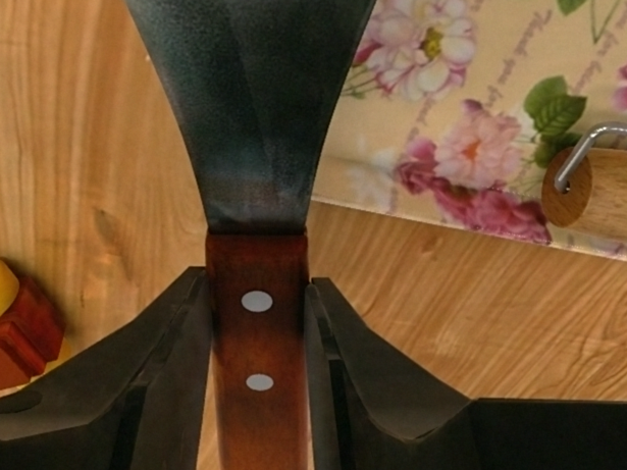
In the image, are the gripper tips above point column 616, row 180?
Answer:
No.
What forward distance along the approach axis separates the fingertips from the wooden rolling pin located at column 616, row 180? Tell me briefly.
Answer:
Around 51 millimeters forward.
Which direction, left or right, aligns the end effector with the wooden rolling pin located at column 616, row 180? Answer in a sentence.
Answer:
For the wooden rolling pin located at column 616, row 180, it's right.
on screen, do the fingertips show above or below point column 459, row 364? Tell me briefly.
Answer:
The fingertips appear above point column 459, row 364 in the shot.
